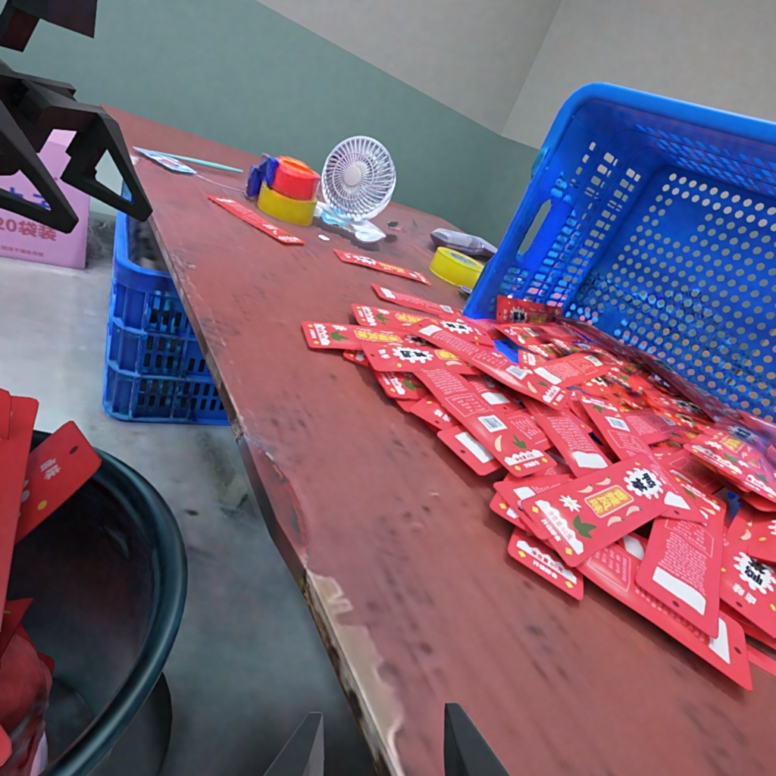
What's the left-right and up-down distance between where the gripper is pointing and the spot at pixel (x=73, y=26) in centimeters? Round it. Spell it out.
Left by twenty centimetres, up by twenty-eight centimetres.
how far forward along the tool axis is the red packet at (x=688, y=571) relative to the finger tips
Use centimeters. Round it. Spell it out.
Thirty centimetres.
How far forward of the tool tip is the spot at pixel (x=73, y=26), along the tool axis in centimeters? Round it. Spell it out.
Twenty-five centimetres.
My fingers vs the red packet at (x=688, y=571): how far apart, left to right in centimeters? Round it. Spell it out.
Right by twenty-seven centimetres.
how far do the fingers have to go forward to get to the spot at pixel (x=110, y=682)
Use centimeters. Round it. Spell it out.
Twenty-five centimetres.
